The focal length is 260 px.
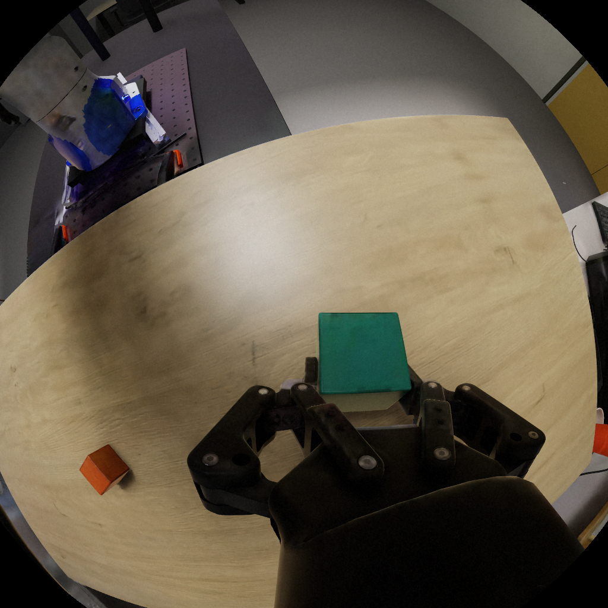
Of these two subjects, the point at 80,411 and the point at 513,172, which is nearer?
the point at 80,411

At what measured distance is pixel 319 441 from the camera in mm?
95

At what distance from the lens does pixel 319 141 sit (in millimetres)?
237

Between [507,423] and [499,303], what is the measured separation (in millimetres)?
196

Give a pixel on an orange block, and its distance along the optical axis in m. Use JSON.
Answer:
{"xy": [108, 465], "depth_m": 0.181}

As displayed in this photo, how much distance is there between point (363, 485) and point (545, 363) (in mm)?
323

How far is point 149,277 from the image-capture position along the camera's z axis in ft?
0.736

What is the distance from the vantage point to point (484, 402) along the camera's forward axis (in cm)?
9.6

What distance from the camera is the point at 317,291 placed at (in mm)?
222

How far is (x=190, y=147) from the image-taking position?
1.046 ft

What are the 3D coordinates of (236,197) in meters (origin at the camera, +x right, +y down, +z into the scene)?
(-0.066, -0.104, 0.231)

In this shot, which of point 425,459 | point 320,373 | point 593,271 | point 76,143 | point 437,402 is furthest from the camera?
point 593,271

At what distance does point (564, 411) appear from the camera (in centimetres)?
20.7

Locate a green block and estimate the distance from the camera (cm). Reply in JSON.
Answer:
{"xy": [350, 380], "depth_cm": 12.9}

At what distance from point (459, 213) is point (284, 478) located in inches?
11.10

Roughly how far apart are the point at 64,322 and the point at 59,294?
1.54 inches

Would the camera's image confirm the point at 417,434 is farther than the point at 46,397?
No

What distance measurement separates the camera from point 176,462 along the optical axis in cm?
20.8

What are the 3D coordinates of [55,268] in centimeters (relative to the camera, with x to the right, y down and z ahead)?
(-33.1, -4.8, 22.7)
